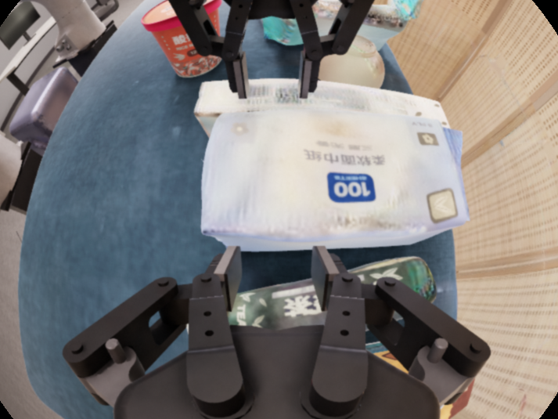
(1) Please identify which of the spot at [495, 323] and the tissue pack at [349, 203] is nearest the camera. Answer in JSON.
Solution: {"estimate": "tissue pack at [349, 203]"}
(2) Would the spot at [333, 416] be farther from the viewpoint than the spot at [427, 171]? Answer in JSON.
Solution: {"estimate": false}
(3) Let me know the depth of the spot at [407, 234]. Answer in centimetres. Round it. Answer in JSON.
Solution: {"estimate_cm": 15}
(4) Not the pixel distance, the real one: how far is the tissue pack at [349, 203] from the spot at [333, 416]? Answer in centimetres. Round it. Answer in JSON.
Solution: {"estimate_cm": 13}
